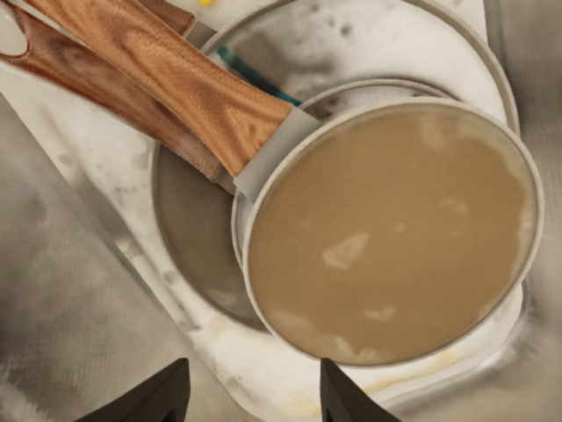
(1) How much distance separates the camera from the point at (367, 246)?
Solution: 7.0 inches
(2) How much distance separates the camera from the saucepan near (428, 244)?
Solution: 7.2 inches
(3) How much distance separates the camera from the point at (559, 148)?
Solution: 8.2 inches
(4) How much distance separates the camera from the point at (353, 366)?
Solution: 8.3 inches
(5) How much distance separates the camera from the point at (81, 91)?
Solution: 6.4 inches
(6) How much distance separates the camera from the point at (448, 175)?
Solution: 6.5 inches
